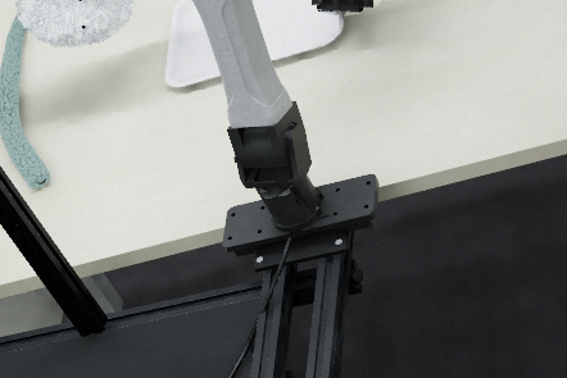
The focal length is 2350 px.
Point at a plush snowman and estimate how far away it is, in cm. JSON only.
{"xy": [82, 7], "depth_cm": 314.1}
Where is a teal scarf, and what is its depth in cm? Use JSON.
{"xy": [32, 164], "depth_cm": 322.4}
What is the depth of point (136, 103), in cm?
323.9
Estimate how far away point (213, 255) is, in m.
4.113
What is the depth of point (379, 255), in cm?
393.0
